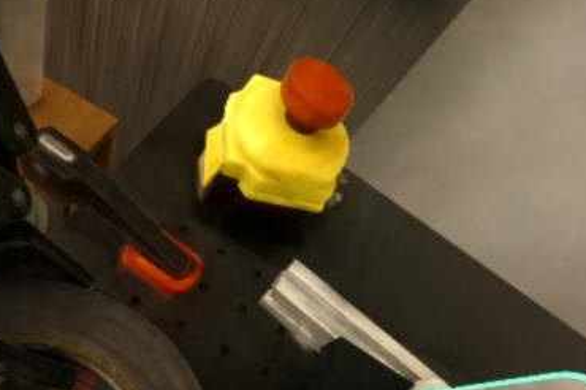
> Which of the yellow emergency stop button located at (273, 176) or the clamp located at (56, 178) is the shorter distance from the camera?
The clamp.
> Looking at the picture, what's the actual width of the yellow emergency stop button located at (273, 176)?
85 millimetres.
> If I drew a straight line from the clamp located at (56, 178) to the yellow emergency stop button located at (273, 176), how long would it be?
106 millimetres.
